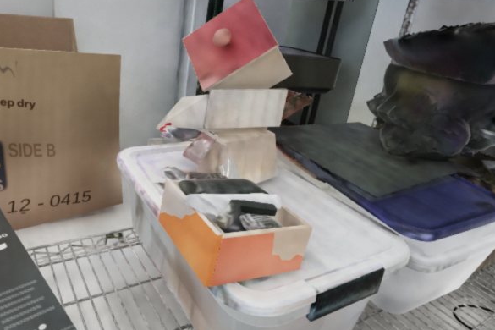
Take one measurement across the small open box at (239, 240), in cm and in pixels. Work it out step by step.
Actual span ≈ 16.8 cm
Opposite edges: (164, 229), (305, 250)
Span in the image = √((305 - 164)² + (250 - 229)²) = 143 px
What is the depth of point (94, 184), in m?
1.003
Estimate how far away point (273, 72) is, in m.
0.562
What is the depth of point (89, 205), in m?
1.011
